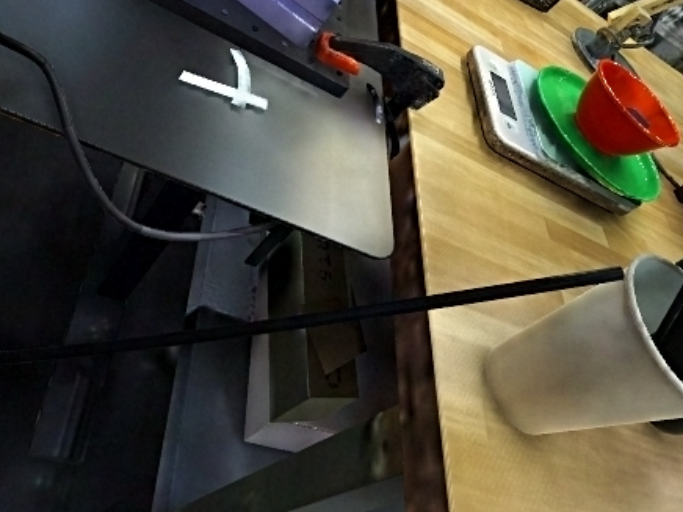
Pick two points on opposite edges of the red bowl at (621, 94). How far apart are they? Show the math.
Real size ~ 9.0 cm
Edges: (586, 83), (653, 150)
Apparent size = sqrt((653 - 586)**2 + (150 - 83)**2) = 95 px
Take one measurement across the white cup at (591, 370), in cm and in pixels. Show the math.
Real size ~ 7.6 cm
Edges: (582, 293), (598, 427)
Apparent size = sqrt((598 - 582)**2 + (427 - 293)**2) = 135 px
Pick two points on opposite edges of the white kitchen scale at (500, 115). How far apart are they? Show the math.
Real size ~ 19.3 cm
Edges: (468, 51), (585, 200)
Apparent size = sqrt((585 - 468)**2 + (200 - 51)**2) = 189 px
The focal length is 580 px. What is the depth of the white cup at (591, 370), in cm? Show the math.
Depth = focal length * real size / apparent size = 580 * 7.6 / 135 = 32.7 cm
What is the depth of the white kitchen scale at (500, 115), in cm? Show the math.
Depth = focal length * real size / apparent size = 580 * 19.3 / 189 = 59.2 cm
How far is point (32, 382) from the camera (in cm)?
91.6
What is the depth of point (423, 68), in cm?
46.6
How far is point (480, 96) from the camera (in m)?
0.57
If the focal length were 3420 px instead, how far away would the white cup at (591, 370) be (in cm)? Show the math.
Depth = focal length * real size / apparent size = 3420 * 7.6 / 135 = 192.5 cm
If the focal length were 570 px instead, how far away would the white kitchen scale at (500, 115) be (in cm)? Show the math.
Depth = focal length * real size / apparent size = 570 * 19.3 / 189 = 58.2 cm
